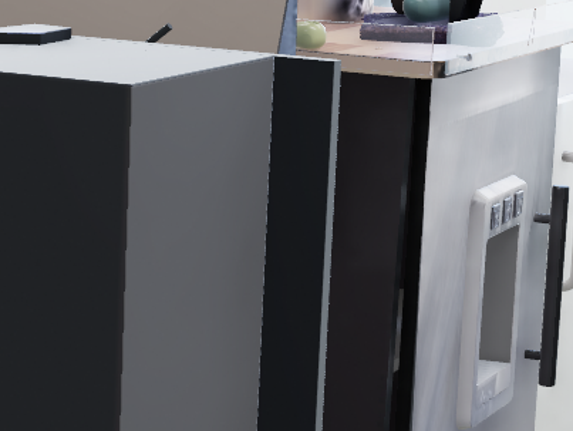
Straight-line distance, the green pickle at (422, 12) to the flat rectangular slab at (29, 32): 0.40 m.
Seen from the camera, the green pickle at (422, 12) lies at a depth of 1.79 m.
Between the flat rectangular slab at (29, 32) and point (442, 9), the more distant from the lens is point (442, 9).
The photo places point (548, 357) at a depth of 2.01 m.
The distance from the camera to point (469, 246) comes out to 1.84 m.
